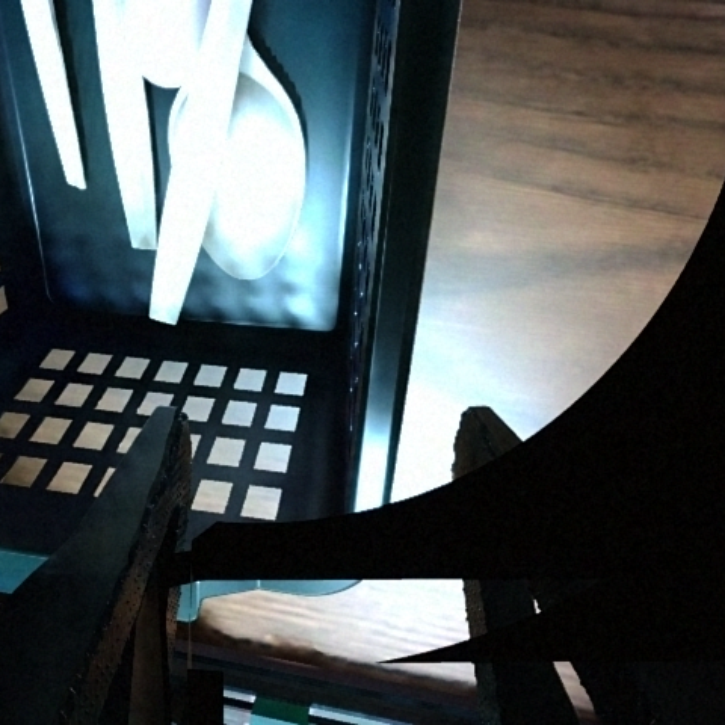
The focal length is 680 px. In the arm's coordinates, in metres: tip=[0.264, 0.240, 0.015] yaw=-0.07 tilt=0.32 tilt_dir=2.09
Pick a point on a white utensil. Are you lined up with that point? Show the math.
White utensil: at (222, 14)
Spot straight below the gripper: (355, 268)
Offset right in the image ~ -0.032 m
Offset up in the image ~ 0.059 m
Image right, in the arm's axes = (cos(yaw), sin(yaw)) = (cos(-0.07), sin(-0.07)) = (0.998, -0.070)
Image up, in the arm's axes = (-sin(yaw), cos(yaw)) = (0.070, 0.998)
Move = offset right * image right + offset up * image up = -0.032 * (0.998, -0.070) + 0.059 * (0.070, 0.998) = (-0.028, 0.061) m
New position = tip + move = (0.264, 0.240) + (-0.028, 0.061) = (0.236, 0.301) m
Length of the move = sqrt((-0.028)**2 + 0.061**2) = 0.067 m
Lined up (within 0.02 m)? 0.067 >= 0.02, so no
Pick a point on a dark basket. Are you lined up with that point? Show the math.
Dark basket: at (53, 249)
Spot straight below the gripper: (355, 268)
Offset right in the image ~ -0.094 m
Offset up in the image ~ -0.008 m (as if seen from straight overhead; perspective puts the point's pixel above the landing spot)
Image right, in the arm's axes = (cos(yaw), sin(yaw)) = (cos(-0.07), sin(-0.07)) = (0.998, -0.070)
Image up, in the arm's axes = (-sin(yaw), cos(yaw)) = (0.070, 0.998)
Move = offset right * image right + offset up * image up = -0.094 * (0.998, -0.070) + (-0.008) * (0.070, 0.998) = (-0.094, -0.001) m
New position = tip + move = (0.264, 0.240) + (-0.094, -0.001) = (0.170, 0.239) m
Length of the move = sqrt((-0.094)**2 + (-0.001)**2) = 0.094 m
Lined up (within 0.02 m)? 0.094 >= 0.02, so no
